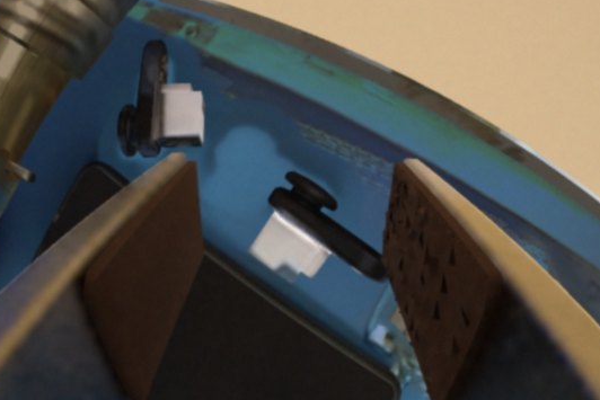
Measured from the fingertips in the gripper frame, the spot at (297, 216) lies 1 millimeter to the right, 17 millimeters down and 34 millimeters forward.
Measured from the fingertips, the spot at (352, 371) is 79 millimeters away.
